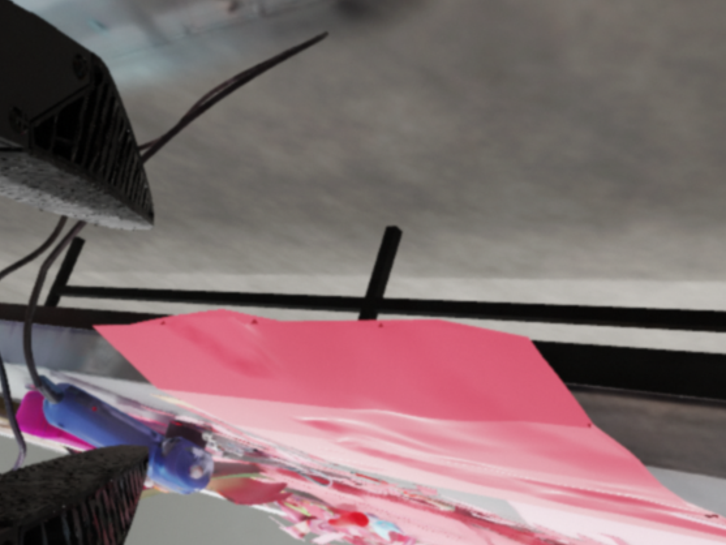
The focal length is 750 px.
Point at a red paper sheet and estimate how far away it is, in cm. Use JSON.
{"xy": [443, 377], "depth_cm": 21.2}
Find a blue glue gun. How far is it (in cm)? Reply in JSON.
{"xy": [95, 419], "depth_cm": 44.7}
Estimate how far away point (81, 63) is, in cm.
14.4
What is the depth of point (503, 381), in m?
0.200
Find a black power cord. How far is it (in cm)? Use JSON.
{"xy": [303, 46], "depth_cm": 51.1}
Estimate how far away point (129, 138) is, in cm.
17.0
